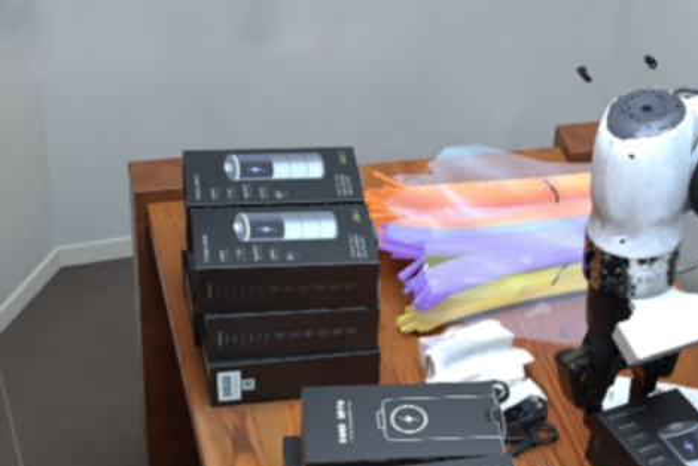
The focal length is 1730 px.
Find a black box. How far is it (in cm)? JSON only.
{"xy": [357, 335], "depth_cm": 182.4}
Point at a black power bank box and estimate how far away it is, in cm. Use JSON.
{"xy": [677, 453], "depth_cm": 164.7}
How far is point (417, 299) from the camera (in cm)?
190.9
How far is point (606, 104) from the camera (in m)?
3.315
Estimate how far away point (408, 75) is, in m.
3.127
